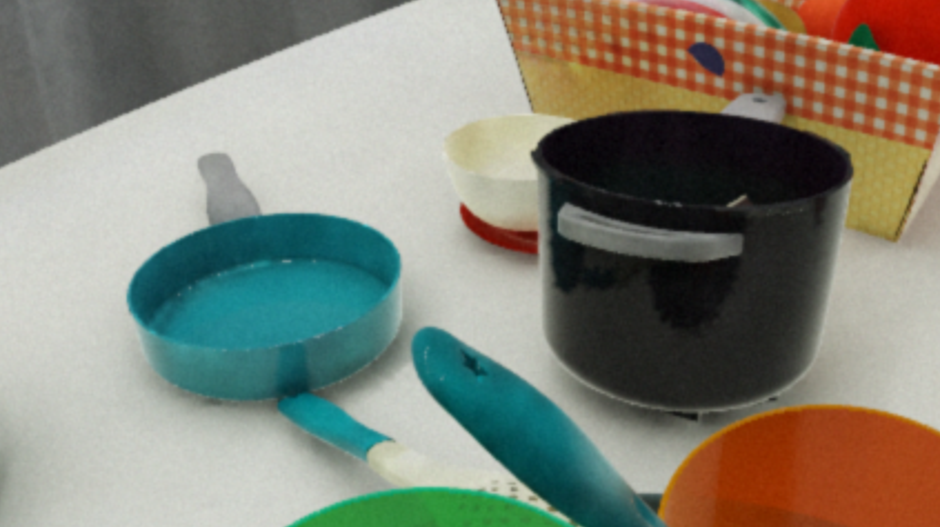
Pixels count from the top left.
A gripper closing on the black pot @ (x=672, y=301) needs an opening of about 10 centimetres.
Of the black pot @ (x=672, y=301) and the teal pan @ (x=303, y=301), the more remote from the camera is the teal pan.
